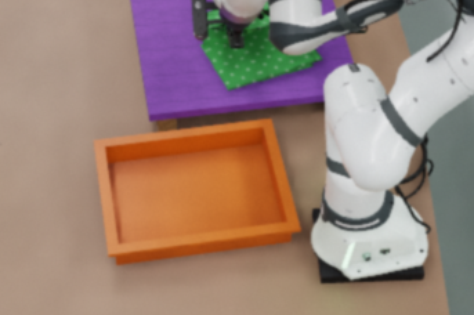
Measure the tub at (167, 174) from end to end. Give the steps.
Real size ≈ 37.3 cm
Edge pixels: (102, 203), (287, 178)
Size in the image = √((287 − 102)² + (203 − 178)²) = 187 px
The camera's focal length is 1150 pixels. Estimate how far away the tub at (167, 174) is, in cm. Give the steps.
Depth = focal length × real size ÷ size in the image = 1150 × 37.3 ÷ 187 = 229.4 cm
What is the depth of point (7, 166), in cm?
241.0
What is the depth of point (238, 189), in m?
2.361
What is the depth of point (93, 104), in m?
2.525
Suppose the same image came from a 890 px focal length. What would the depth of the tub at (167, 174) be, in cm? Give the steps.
Depth = focal length × real size ÷ size in the image = 890 × 37.3 ÷ 187 = 177.5 cm
